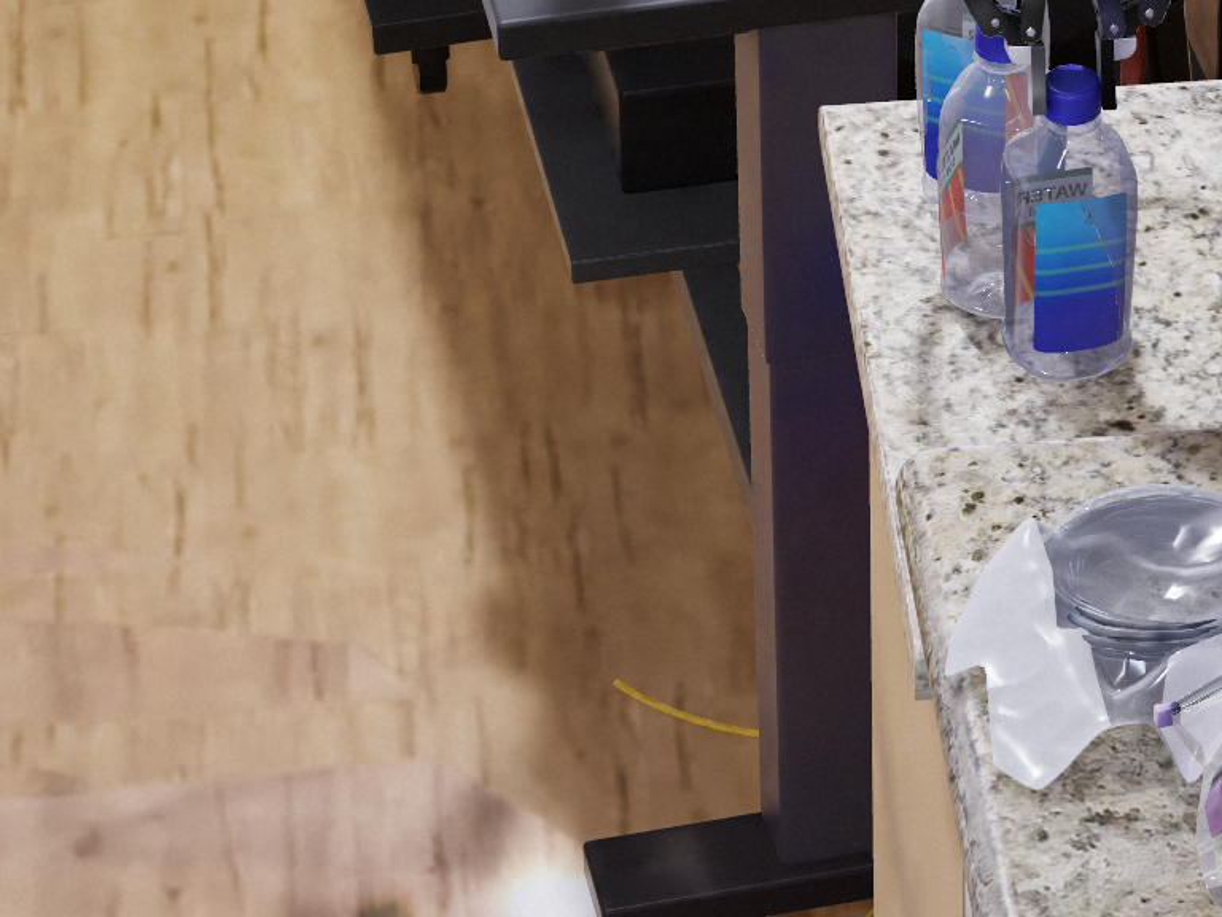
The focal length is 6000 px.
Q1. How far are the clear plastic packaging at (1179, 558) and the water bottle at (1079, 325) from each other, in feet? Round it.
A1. About 1 ft apart.

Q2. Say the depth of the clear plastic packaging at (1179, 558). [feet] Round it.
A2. Around 9 ft.

